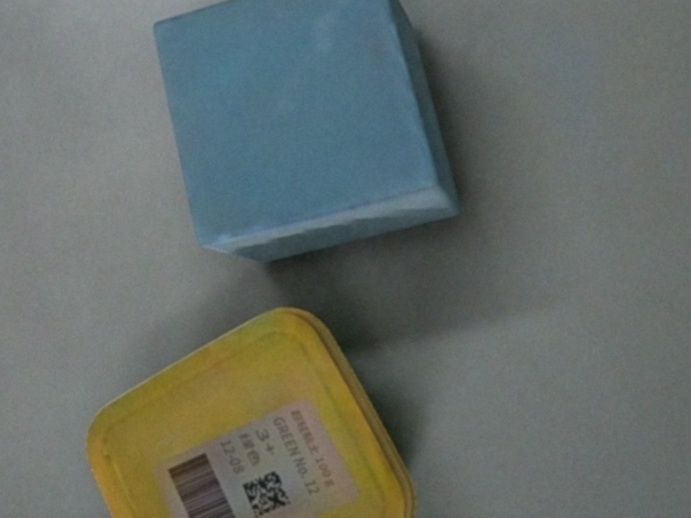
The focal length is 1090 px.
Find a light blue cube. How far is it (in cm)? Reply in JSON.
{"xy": [304, 121], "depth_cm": 31.0}
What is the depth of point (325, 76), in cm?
31.0
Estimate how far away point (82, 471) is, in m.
0.388
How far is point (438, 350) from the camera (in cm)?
35.4
